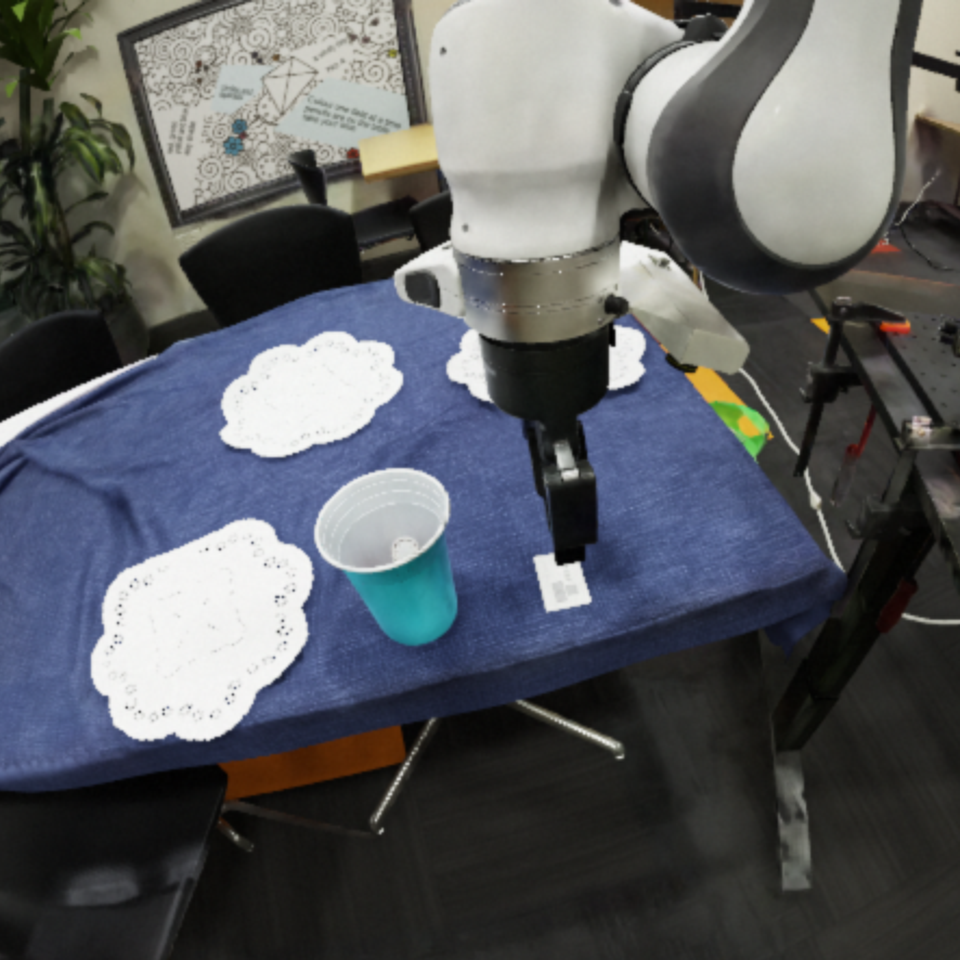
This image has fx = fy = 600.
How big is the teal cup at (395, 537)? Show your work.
True size ≈ 13.3 cm
Opposite edges: (351, 481), (456, 613)
Size in the image = √((456 - 351)² + (613 - 481)²) = 169 px
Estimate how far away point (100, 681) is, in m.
0.435
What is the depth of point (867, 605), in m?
0.673
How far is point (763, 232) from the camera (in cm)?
17.6
